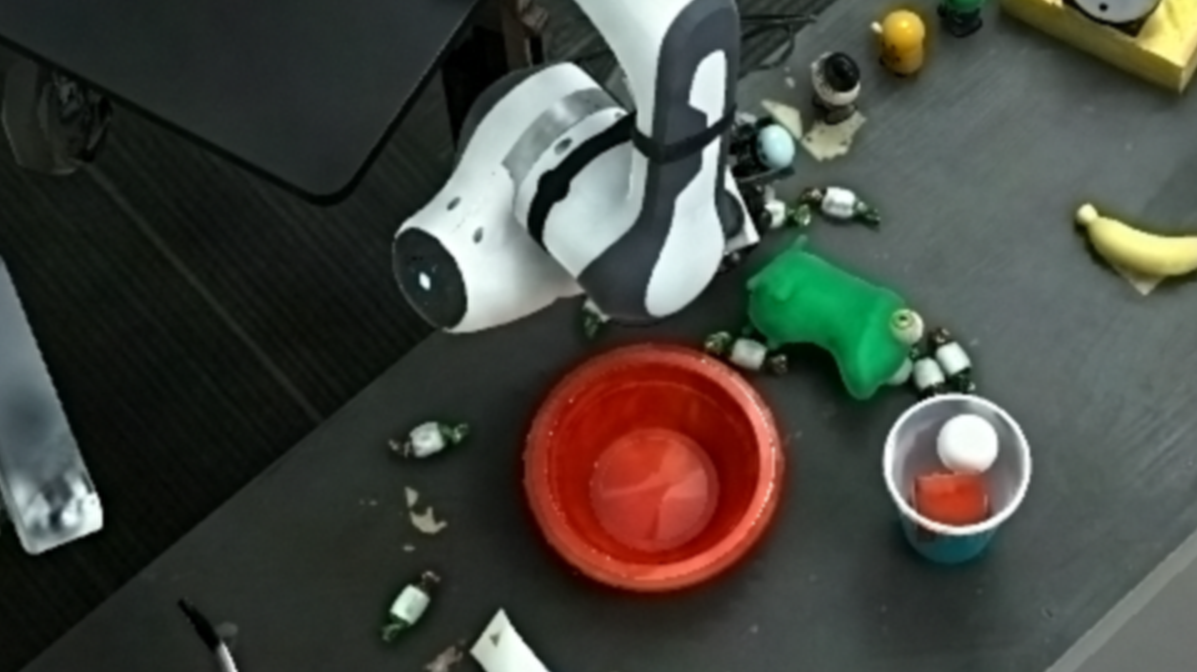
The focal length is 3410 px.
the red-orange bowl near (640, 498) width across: 0.6ft
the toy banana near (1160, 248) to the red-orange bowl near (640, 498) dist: 1.3ft
